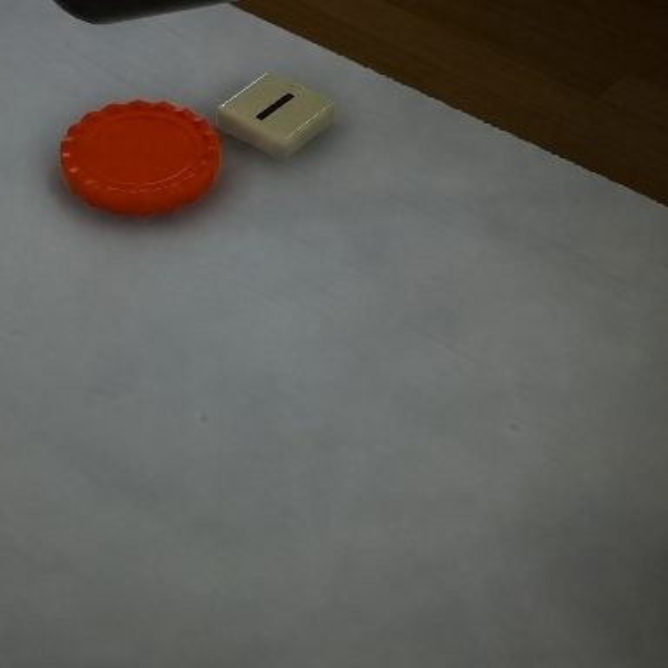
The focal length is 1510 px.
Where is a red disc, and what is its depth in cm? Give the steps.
Location: (181, 148)
Edge pixels: (59, 158), (220, 158)
Span in pixels = 220 - 59 = 161 px
Actual span ~ 3.2 cm
Depth = focal length * actual span / span in pixels = 1510 * 3.2 / 161 = 30.0 cm
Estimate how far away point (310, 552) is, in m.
0.241
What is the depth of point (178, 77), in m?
0.332
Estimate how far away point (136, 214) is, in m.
0.298
